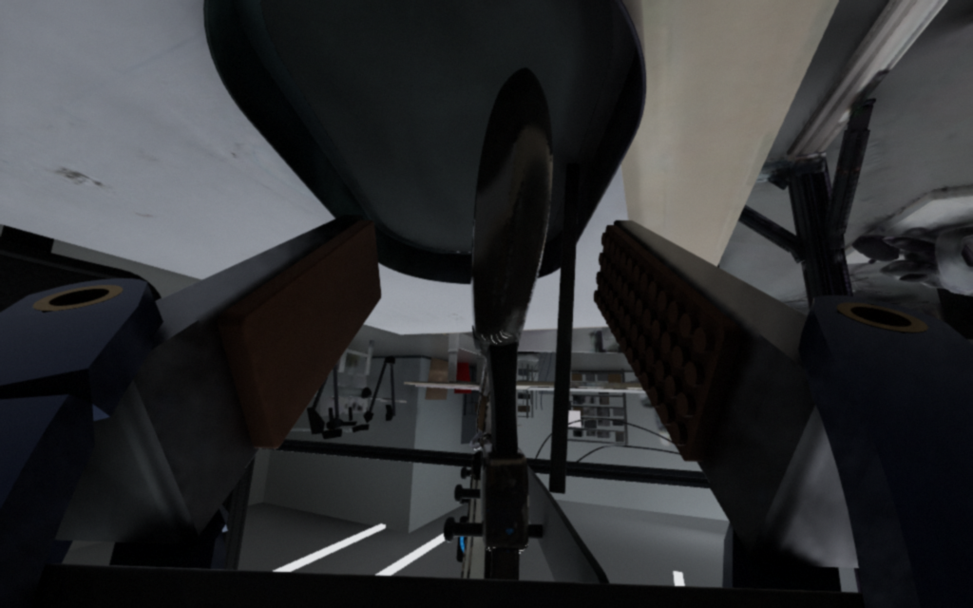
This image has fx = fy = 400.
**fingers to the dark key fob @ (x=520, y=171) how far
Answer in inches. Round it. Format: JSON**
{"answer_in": 1}

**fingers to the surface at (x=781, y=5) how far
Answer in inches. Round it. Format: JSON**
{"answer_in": 7}

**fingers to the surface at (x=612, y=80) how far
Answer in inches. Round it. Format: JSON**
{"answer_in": 5}

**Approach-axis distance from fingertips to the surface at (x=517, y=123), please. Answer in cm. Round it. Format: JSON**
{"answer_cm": 2}

